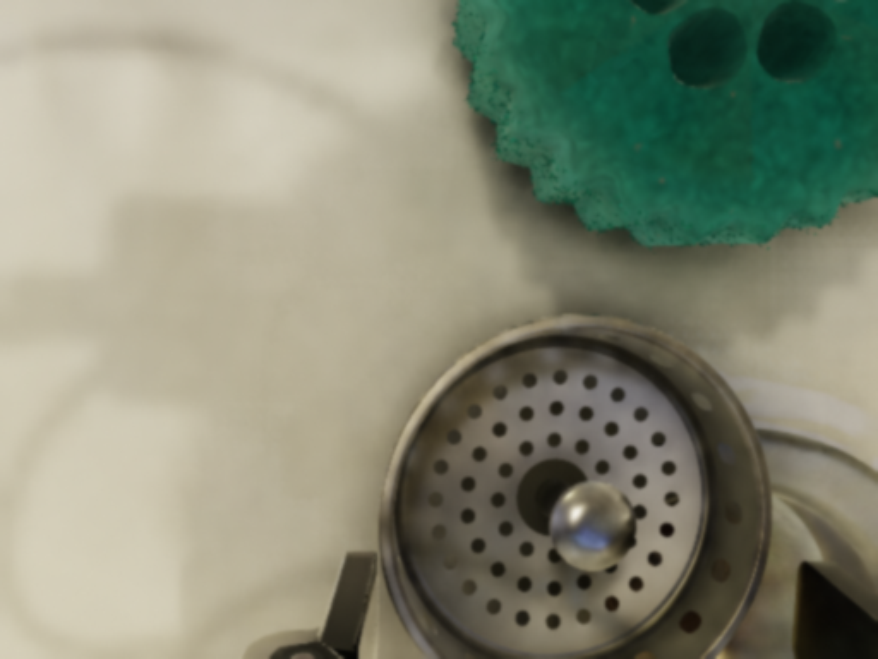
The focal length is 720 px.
- in-plane offset from the gripper's centerline to pixel (x=422, y=187): 3.4 centimetres to the left; 8.5 centimetres up
- pixel (x=84, y=194) left/right from fingers: 11.1 centimetres to the left
- forward distance from the jaw tips along the approach axis to pixel (x=84, y=194): 1.4 centimetres
- gripper advance to level with pixel (x=338, y=175): 1.7 centimetres
- lateral correction for pixel (x=338, y=175): 5.3 centimetres to the left
